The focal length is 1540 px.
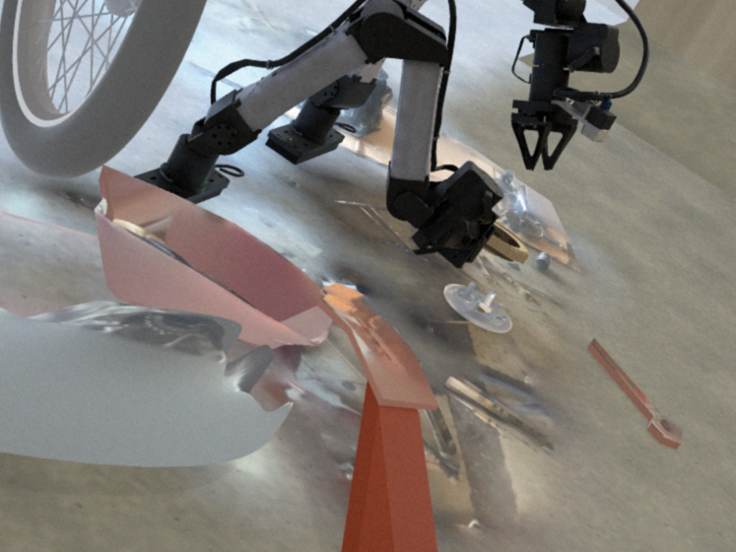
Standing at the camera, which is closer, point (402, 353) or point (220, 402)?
point (220, 402)

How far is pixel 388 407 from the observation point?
1.785 m

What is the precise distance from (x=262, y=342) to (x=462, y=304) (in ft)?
1.701

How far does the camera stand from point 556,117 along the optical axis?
7.616 feet

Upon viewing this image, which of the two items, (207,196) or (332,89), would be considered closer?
(207,196)

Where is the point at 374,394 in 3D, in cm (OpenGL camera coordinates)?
(0.8, -13.8, -179.4)

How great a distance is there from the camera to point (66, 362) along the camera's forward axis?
5.271 feet

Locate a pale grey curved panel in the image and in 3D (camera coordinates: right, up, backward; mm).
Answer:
(58, 402), at (-310, -127, -1543)

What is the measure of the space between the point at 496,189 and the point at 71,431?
0.884 meters

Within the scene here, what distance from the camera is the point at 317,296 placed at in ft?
6.630

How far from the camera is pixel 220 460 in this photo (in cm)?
161.9

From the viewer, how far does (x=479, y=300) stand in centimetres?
238.0

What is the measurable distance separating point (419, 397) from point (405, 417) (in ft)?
0.149

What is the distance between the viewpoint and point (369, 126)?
2839mm

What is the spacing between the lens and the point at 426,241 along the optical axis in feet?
7.299

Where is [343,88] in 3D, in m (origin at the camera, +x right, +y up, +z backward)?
(-0.041, 0.309, -2.540)

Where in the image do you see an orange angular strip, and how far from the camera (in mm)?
[392, 455], 1729 mm

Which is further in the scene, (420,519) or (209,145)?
(209,145)

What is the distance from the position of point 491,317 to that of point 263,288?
0.491 meters

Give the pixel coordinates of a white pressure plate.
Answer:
(502, 320)
